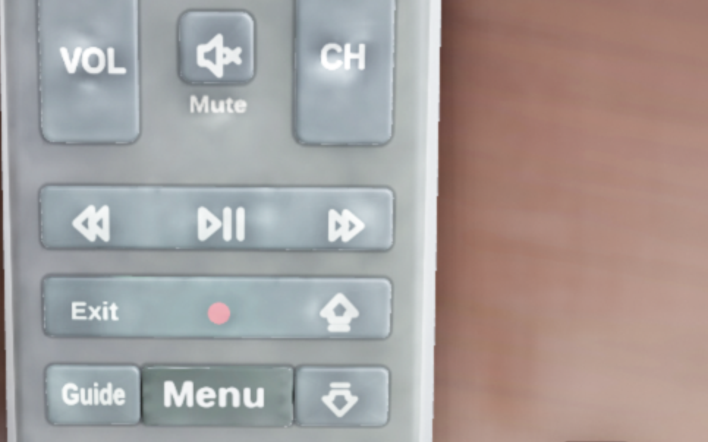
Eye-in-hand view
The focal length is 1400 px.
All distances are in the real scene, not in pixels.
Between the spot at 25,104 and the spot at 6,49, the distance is 6 millimeters.
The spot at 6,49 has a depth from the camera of 139 millimeters.
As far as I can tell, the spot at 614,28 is 158 millimeters from the camera.
